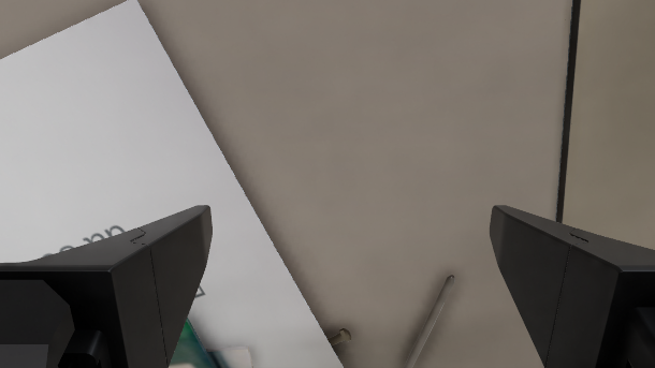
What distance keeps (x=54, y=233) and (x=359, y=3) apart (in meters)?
0.17

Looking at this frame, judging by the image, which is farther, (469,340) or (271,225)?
(469,340)

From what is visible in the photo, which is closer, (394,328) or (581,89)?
(581,89)

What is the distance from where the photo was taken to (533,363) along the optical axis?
0.34m

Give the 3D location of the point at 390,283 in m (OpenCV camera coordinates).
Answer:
(0.030, 0.047, 0.320)

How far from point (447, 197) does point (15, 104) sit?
0.604ft

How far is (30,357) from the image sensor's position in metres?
0.11

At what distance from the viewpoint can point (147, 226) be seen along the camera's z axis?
0.570ft

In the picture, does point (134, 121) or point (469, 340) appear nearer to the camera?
point (134, 121)

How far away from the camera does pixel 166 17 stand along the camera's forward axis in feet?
0.85

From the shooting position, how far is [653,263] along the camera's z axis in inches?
5.44

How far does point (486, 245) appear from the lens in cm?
30.8

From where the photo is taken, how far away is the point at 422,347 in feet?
1.10

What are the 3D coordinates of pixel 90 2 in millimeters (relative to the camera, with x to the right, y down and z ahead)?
(-90, -69, 256)

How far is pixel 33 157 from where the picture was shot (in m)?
0.28

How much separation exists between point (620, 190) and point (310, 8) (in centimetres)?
15.4

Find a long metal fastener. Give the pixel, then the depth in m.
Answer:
(418, 349), 0.334 m

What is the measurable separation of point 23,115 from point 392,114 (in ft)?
0.49
